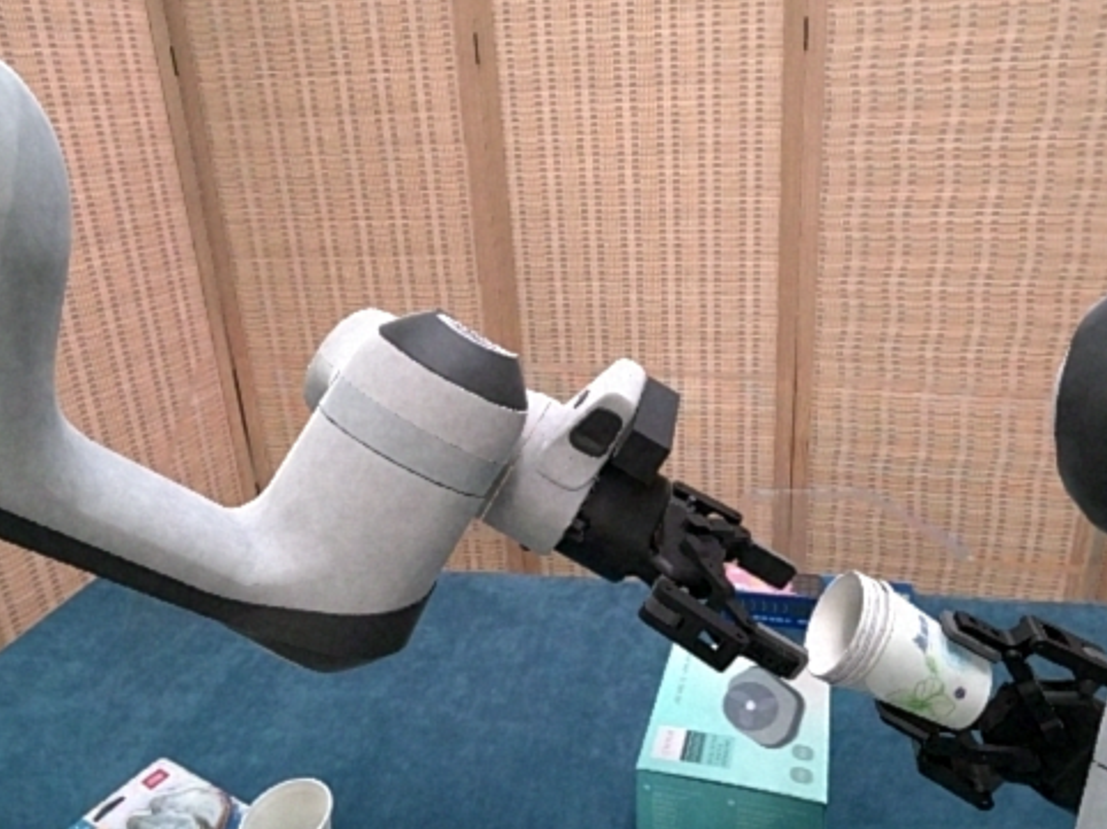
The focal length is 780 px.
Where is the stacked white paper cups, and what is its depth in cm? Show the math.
Pixel: (945, 678)
Opposite edges: (907, 711), (938, 624)
Size in pixels = √((938 − 907)² + (711 − 624)²) = 92 px
Physical size ≈ 5.7 cm
Distance = focal length × physical size / size in pixels = 780 × 5.7 / 92 = 48.3 cm
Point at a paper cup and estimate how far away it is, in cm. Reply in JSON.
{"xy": [302, 814], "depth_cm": 68.6}
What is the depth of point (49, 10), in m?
1.115
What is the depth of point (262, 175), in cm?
134.2
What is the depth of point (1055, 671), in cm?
88.7
